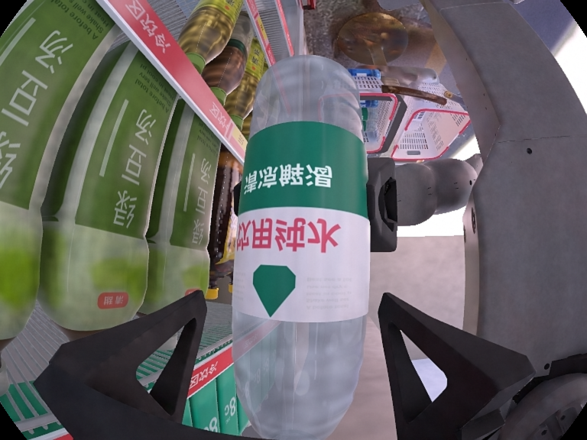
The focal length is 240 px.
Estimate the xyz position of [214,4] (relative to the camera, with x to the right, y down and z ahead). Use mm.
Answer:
(-103, -281, 207)

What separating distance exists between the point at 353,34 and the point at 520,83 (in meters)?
1.232

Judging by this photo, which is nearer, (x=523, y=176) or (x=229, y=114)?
(x=523, y=176)

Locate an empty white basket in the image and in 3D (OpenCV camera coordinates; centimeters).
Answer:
[450,132], at (76.4, -42.6, 92.9)

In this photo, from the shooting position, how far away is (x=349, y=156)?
9.3 centimetres

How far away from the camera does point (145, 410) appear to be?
0.050 m

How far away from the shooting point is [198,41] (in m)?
0.204

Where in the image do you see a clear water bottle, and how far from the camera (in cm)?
(301, 142), 8.9 cm

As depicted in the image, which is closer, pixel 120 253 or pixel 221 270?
pixel 120 253

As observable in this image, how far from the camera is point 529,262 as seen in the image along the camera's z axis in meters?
0.158

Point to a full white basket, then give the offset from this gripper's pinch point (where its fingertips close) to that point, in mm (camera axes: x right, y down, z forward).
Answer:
(373,147), offset (407, -409, 1018)

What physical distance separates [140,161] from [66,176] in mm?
54

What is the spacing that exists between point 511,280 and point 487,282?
30 millimetres

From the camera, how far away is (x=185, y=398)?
78mm

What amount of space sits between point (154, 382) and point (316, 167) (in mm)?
178

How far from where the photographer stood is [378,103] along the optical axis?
3.002ft

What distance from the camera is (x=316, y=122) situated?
0.297ft

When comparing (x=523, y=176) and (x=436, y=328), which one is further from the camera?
(x=523, y=176)

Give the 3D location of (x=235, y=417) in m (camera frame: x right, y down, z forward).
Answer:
(-0.079, 0.271, 0.241)

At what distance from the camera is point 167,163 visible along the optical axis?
0.596 feet
